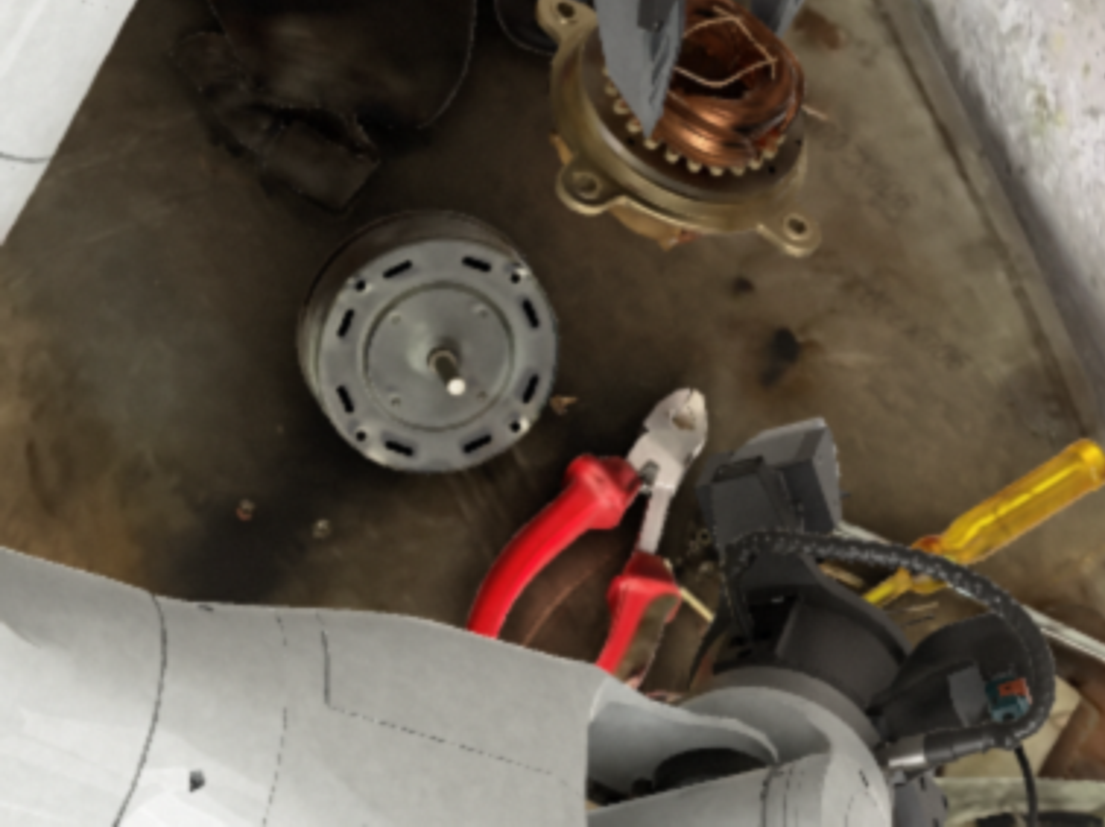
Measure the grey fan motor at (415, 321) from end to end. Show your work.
True size ≈ 9.8 cm
Endpoints: (355, 231), (502, 451)
Size in the image = √((502 - 355)² + (451 - 231)²) = 265 px
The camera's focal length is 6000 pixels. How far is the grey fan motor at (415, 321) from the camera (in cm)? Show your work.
Depth = focal length × true size / size in the image = 6000 × 9.8 / 265 = 221.9 cm
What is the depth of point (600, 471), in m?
2.234
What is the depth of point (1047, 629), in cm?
226.4
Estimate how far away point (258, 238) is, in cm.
227.6
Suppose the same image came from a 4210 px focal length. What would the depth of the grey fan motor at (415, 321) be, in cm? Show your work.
Depth = focal length × true size / size in the image = 4210 × 9.8 / 265 = 155.7 cm
